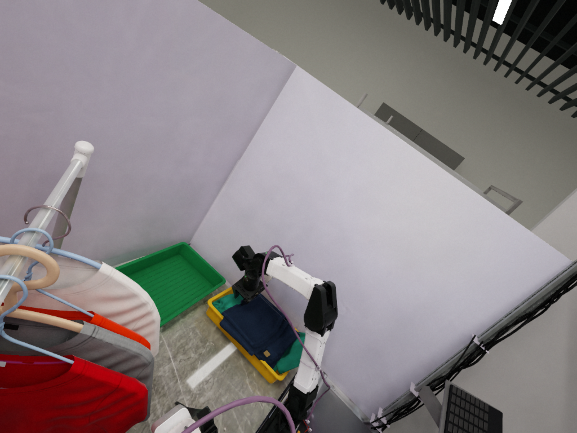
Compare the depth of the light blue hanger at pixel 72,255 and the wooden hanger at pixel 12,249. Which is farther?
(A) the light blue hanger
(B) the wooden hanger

(A) the light blue hanger

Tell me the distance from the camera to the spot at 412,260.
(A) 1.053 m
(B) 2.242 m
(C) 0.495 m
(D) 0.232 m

(A) 1.053 m

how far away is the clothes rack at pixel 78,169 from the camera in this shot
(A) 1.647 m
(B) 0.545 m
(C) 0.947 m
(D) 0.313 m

(B) 0.545 m

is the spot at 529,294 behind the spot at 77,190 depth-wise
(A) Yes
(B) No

(A) Yes

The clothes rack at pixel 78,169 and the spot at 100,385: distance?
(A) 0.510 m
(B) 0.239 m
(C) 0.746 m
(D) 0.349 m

(D) 0.349 m

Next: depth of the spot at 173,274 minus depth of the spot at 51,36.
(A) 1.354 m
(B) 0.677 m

(B) 0.677 m

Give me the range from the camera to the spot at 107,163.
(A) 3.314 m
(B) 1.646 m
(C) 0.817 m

(C) 0.817 m

